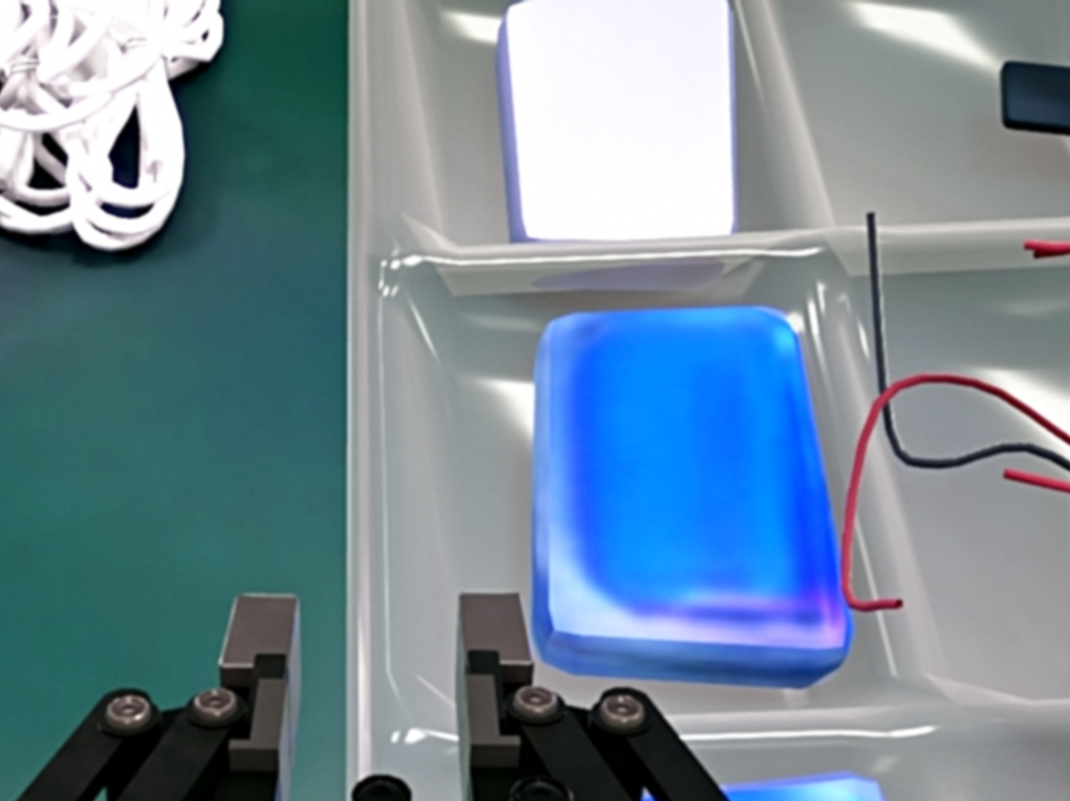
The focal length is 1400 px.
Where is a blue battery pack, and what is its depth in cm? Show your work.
Position in the image: (724, 451)
Edges: (532, 495), (828, 499)
Size in pixels = √((828 - 532)² + (499 - 495)²) = 296 px
Actual size ≈ 5.3 cm
Distance = focal length × actual size / size in pixels = 1400 × 5.3 / 296 = 25.1 cm
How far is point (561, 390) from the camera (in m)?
0.264
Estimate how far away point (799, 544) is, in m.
0.248
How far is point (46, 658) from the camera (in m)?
0.262
